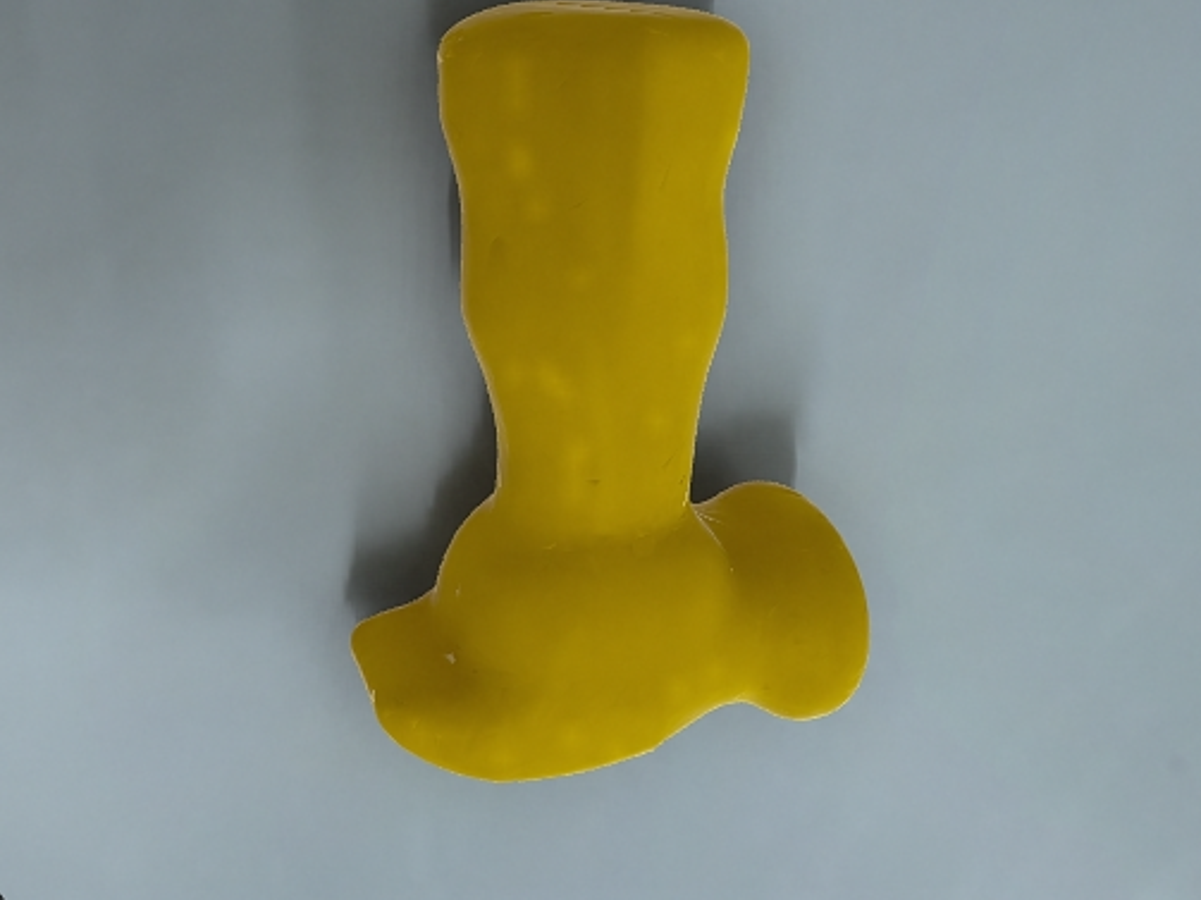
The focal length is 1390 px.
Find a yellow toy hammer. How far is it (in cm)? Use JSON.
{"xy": [710, 617], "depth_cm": 19.8}
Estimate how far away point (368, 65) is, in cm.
18.4
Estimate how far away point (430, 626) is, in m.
0.21
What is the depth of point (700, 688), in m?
0.20
